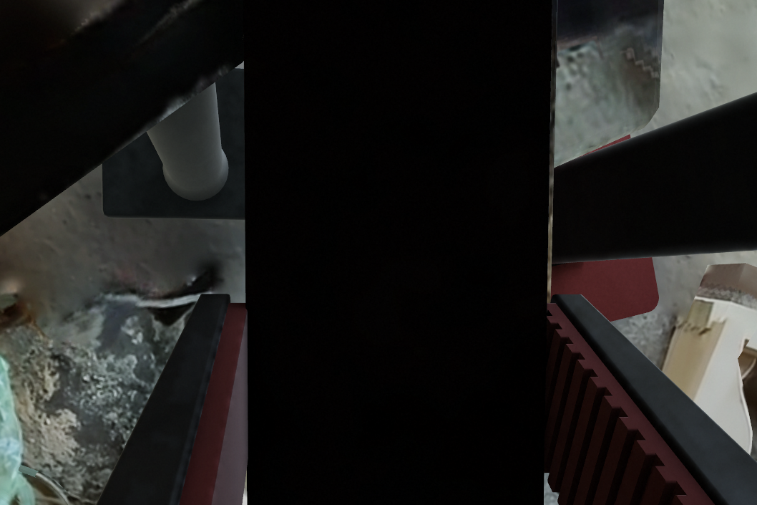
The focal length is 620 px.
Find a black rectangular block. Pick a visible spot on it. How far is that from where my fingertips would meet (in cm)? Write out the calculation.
Where the fingertips would meet: pixel (387, 359), depth ~ 10.1 cm
Black rectangular block: pixel (391, 375), depth ~ 9.3 cm
Forward = object depth - fingertip depth = 9.3 - 10.1 = -0.8 cm
Right of the fingertips ~ 0.0 cm
Down from the fingertips ~ 0.2 cm
Total distance = sqrt(forward**2 + right**2 + down**2) = sqrt((-0.8)**2 + 0.0**2 + 0.2**2) = 0.8 cm
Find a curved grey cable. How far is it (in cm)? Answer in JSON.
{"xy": [50, 482], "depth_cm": 113.7}
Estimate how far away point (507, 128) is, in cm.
9.0
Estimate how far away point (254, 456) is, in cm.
9.5
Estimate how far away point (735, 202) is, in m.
0.647
